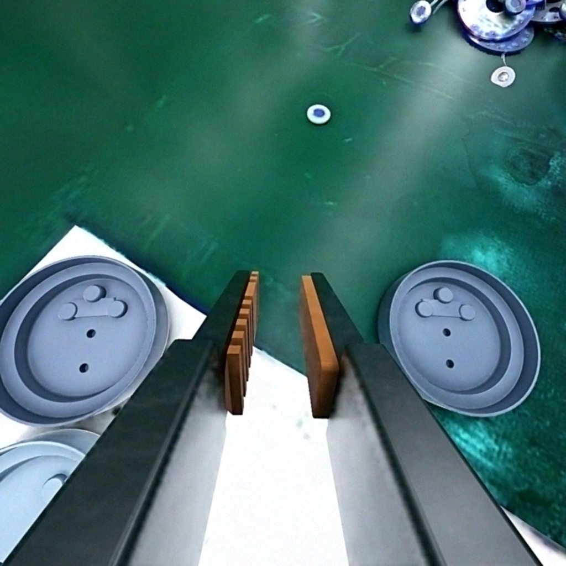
- For alignment with the small white ring at (314, 111), how much vertical motion in the tool frame does the gripper need?
- Up: 7.3 centimeters.
- is the small oval disc at (418, 15) on the gripper's right side
(Y/N)
- Y.
- Should the TCP slide left or right to align with the small white ring at (314, 111)?
- Right.
- Suppose you drive the end effector forward by 5 centimeters. Would you still come up short of the surface at (229, 141)? (Y/N)
- Y.
- Aligning with the surface at (173, 89). Lateral correction? Vertical correction?
- Left: 6.8 centimeters, up: 8.7 centimeters.
- What's the left-right, up-down, front-back correction to get the jaws on the surface at (501, 40)?
- Right: 16.7 centimeters, up: 12.9 centimeters, forward: 15.9 centimeters.
- How far left or right should I steer the arm to line up with the surface at (229, 141)?
- Left: 3.0 centimeters.
